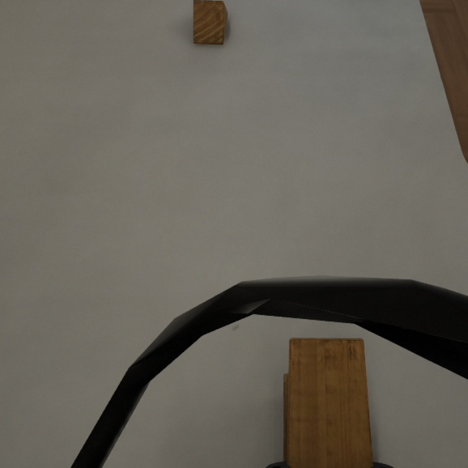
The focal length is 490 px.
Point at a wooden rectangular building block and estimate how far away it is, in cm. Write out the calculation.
Location: (329, 441)
Endpoints: (287, 410), (369, 410)
Size in the image = 369 − 287 = 82 px
True size ≈ 3.0 cm
Depth = focal length × true size / size in the image = 490 × 3.0 / 82 = 17.9 cm
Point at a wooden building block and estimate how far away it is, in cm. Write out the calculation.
Location: (209, 23)
Endpoints: (210, 0), (210, 44)
Size in the image = 44 − 0 = 44 px
True size ≈ 3.4 cm
Depth = focal length × true size / size in the image = 490 × 3.4 / 44 = 37.9 cm
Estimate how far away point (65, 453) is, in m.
0.22
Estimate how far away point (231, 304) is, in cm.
7.1
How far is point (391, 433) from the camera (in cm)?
22.8
